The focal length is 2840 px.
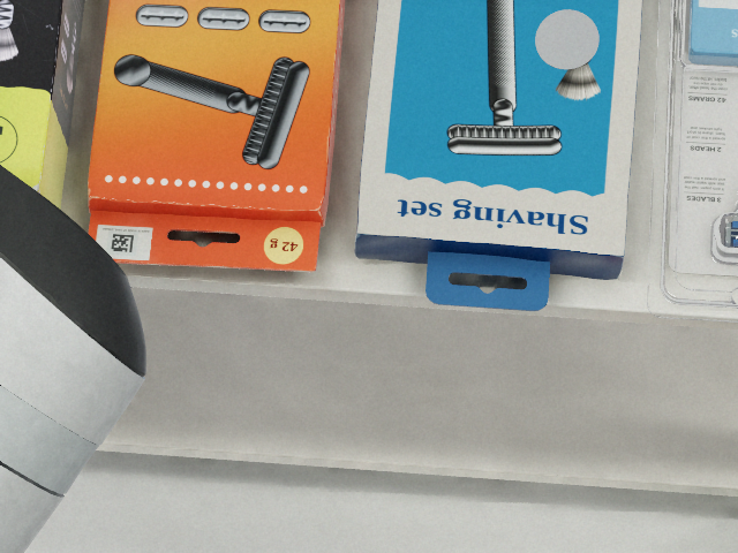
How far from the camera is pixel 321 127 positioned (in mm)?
1207

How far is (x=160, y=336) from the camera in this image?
1505 mm

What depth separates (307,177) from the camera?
1200 mm

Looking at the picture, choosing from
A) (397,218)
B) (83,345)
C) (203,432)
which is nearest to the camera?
(83,345)

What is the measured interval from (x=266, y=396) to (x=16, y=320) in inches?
26.27

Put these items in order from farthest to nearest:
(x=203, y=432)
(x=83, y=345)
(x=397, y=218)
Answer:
(x=203, y=432) → (x=397, y=218) → (x=83, y=345)

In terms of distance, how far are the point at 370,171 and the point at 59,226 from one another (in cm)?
35.4

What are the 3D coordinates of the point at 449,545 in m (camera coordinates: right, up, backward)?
(0.043, -0.145, -1.532)

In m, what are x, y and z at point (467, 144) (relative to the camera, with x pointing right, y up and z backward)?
(0.041, 0.056, -1.193)

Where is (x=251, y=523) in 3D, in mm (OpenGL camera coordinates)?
(-63, -134, -1539)

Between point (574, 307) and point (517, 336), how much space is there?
296 mm

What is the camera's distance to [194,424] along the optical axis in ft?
4.89

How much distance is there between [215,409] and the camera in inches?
58.73

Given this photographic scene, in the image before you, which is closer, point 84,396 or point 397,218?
point 84,396

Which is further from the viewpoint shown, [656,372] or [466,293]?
[656,372]

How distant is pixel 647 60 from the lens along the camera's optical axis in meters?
1.24

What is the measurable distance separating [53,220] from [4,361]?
0.05 m

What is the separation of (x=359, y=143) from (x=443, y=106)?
50mm

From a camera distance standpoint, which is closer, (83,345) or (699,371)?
(83,345)

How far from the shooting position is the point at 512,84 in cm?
120.2

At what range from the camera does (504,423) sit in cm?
148.5

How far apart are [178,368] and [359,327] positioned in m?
0.10

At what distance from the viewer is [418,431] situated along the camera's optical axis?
4.871 feet
